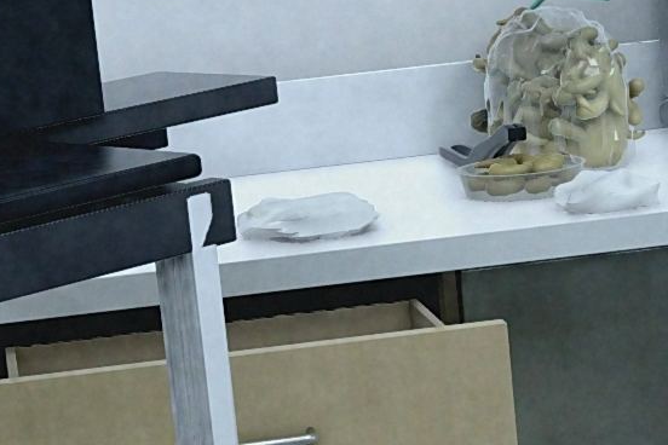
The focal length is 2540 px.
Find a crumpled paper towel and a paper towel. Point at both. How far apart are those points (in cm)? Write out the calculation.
Crumpled paper towel: at (581, 198), depth ≈ 241.8 cm
Paper towel: at (307, 225), depth ≈ 244.2 cm
Difference across the image ≈ 26.1 cm
Depth difference = 244.2 − 241.8 = 2.4 cm
Distance = √(difference across the image² + depth difference²) = √(26.1² + 2.4²) = 26.2 cm
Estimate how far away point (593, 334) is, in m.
2.421
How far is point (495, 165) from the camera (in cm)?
256.9
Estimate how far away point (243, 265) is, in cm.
235.8
